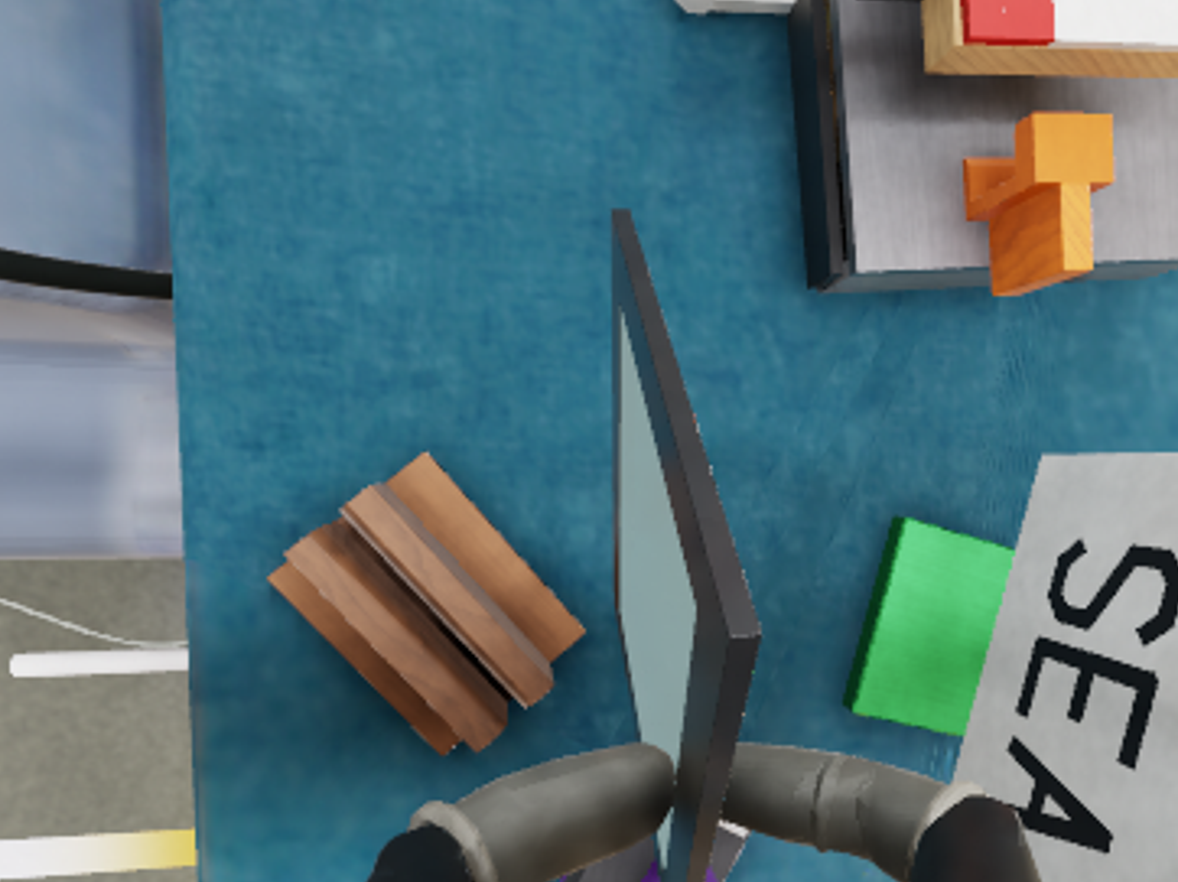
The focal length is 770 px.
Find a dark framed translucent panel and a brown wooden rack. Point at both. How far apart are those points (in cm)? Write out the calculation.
Dark framed translucent panel: at (714, 606), depth ≈ 9.4 cm
Brown wooden rack: at (408, 571), depth ≈ 25.1 cm
Offset across the image ≈ 9.6 cm
Depth offset = 25.1 − 9.4 = 15.7 cm
Total distance = √(offset across the image² + depth offset²) = √(9.6² + 15.7²) = 18.4 cm
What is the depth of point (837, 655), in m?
0.328
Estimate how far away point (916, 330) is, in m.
0.326
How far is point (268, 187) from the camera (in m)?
0.266
